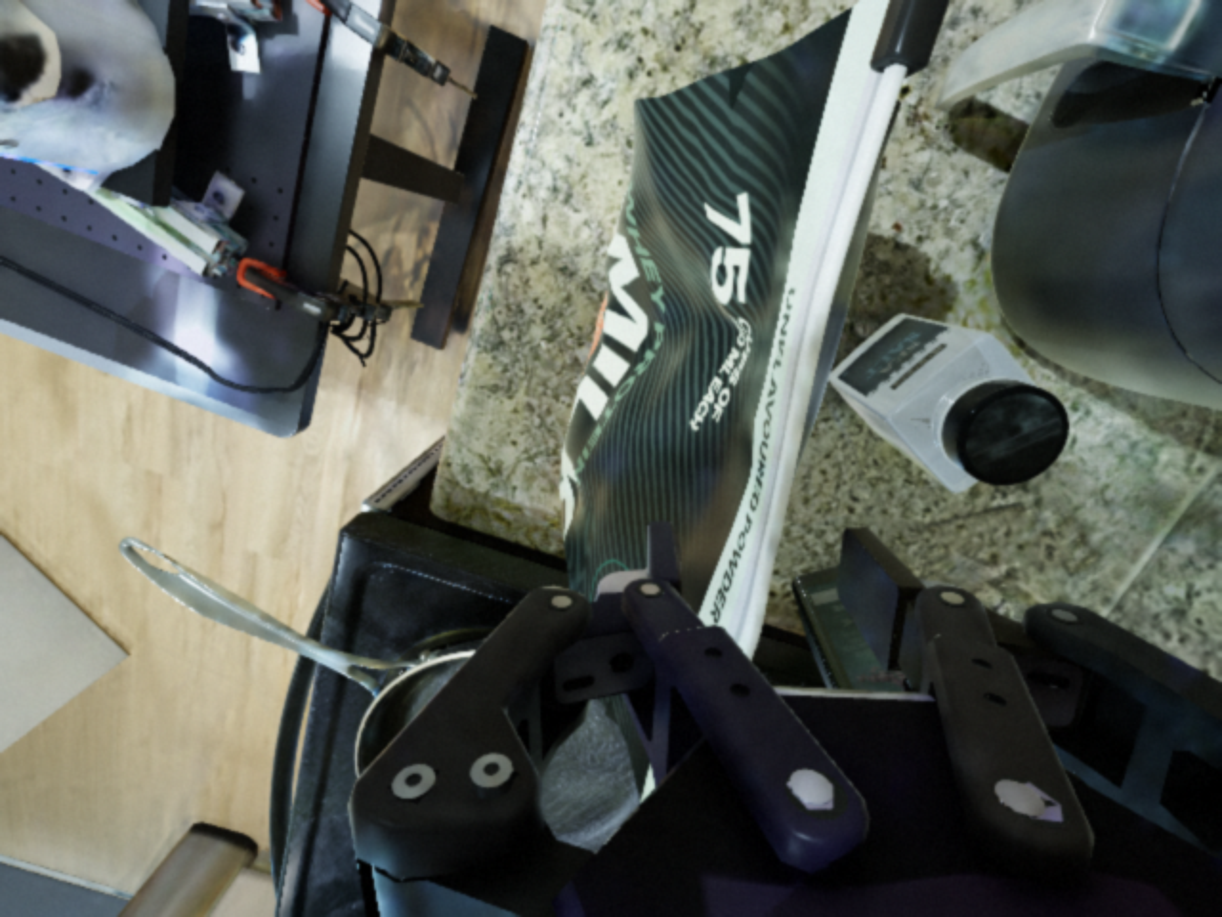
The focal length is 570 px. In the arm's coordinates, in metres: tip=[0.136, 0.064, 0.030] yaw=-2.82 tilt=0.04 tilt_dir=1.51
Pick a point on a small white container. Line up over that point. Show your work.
Small white container: at (919, 363)
Going straight down, the gripper lands at: (751, 545)
Error right in the image ~ 0.132 m
Error up in the image ~ 0.022 m
Image right, in the arm's axes = (cos(yaw), sin(yaw)) = (cos(-2.82), sin(-2.82)) = (-0.949, -0.316)
Image up, in the arm's axes = (-sin(yaw), cos(yaw)) = (0.316, -0.949)
Move = error right * image right + error up * image up = 0.132 * (-0.949, -0.316) + 0.022 * (0.316, -0.949) = (-0.118, -0.063) m
Target = tip + move = (0.136, 0.064) + (-0.118, -0.063) = (0.018, 0.001) m
Distance to move = sqrt((-0.118)**2 + (-0.063)**2) = 0.134 m
Lined up before the move (within 0.02 m)? 0.134 >= 0.02, so no
